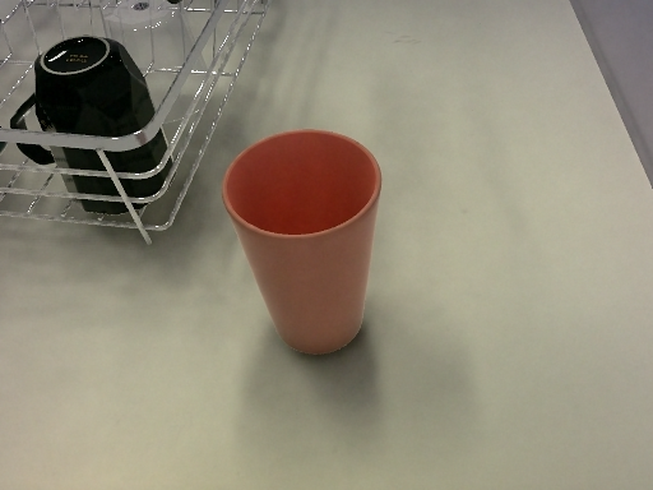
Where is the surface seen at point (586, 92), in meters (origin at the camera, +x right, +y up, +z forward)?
(0.234, 0.137, 0.625)

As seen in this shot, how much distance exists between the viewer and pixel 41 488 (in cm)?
40.7

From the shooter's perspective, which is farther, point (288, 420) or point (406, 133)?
point (406, 133)

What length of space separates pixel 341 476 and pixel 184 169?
0.997 feet

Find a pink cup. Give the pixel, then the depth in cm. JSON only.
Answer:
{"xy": [325, 240], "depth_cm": 35.7}

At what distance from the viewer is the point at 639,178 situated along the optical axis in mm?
547

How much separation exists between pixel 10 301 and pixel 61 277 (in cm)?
3.9

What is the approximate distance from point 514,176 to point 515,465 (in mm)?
245

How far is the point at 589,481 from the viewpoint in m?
0.388

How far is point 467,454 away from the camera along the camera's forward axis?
1.325 feet

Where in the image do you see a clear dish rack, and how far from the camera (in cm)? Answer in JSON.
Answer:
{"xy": [163, 110], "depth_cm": 45.5}

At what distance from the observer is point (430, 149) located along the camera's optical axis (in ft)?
1.924

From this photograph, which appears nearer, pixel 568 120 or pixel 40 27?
pixel 568 120

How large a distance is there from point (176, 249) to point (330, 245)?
0.203 m

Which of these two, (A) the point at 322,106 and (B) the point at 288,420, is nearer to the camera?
(B) the point at 288,420

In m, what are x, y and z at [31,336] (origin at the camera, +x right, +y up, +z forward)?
(-0.205, -0.063, 0.483)

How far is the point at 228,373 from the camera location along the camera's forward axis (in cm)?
45.2

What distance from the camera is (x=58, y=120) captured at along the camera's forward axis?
1.522 ft

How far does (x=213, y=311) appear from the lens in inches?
19.14
